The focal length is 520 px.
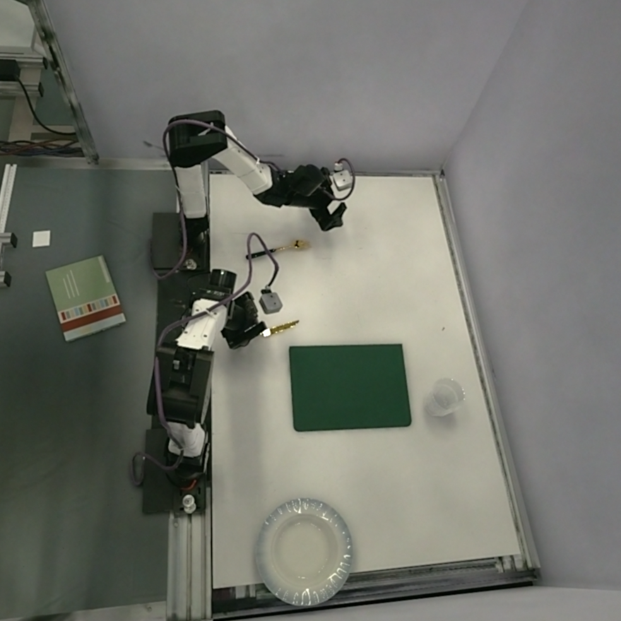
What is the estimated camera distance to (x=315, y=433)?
127.2cm

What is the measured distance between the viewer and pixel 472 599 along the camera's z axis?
42.27 inches

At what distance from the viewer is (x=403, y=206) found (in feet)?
5.294

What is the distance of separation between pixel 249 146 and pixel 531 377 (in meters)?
1.010

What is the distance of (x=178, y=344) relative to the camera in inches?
34.34

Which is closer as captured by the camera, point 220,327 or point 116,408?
point 220,327

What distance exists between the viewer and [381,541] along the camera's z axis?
118.4 centimetres

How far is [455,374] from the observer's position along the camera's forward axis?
1.387m

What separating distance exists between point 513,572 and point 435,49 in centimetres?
128.7

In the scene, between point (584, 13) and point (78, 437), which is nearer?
point (584, 13)

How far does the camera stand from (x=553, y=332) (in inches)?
44.99

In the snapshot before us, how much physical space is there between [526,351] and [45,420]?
113.7 centimetres

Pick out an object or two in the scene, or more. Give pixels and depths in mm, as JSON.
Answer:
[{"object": "white plate", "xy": [314, 550], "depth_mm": 1152}, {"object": "colorful booklet", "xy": [89, 281], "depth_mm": 1360}, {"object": "dark green placemat", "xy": [322, 394], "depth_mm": 1304}, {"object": "clear cup", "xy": [449, 399], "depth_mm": 1327}]

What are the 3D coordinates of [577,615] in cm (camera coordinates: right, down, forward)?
(37.1, 42.4, 72.5)

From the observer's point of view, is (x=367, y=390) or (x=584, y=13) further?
(x=367, y=390)

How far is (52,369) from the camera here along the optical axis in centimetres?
126.0

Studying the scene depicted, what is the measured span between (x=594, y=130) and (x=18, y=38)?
1268mm

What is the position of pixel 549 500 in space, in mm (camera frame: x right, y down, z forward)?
(537, 428, 1174)
